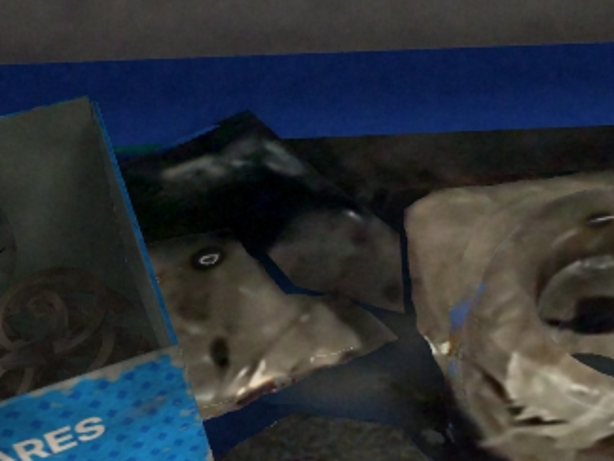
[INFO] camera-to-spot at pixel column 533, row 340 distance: 37.3 cm
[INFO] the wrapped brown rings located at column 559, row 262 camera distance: 41.5 cm
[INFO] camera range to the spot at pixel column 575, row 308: 43.2 cm
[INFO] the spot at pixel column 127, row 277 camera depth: 44.1 cm
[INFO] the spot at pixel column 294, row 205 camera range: 52.1 cm
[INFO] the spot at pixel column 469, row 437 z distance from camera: 41.9 cm
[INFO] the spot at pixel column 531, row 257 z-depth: 40.3 cm
